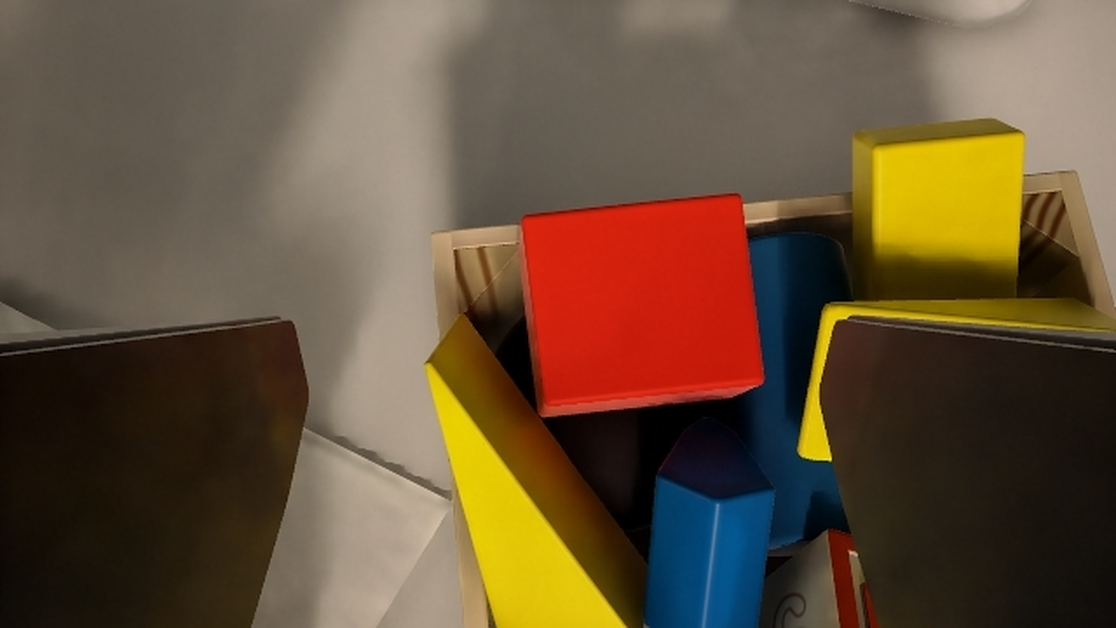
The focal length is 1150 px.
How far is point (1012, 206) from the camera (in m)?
0.217
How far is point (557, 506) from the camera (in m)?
0.206
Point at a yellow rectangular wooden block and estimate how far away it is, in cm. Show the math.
Position in the image: (926, 245)
Edges: (853, 210), (1021, 210)
Size in the image = 1021 - 853 = 168 px
Real size ~ 3.1 cm
Depth = focal length * real size / size in the image = 1150 * 3.1 / 168 = 21.2 cm
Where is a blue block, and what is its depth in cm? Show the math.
Position in the image: (717, 496)
Edges: (652, 519), (770, 530)
Size in the image = sqrt((770 - 652)**2 + (530 - 519)**2) = 119 px
Real size ~ 2.1 cm
Depth = focal length * real size / size in the image = 1150 * 2.1 / 119 = 20.3 cm
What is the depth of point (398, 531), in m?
0.269
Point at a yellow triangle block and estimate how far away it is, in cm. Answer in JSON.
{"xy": [517, 471], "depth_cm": 20.0}
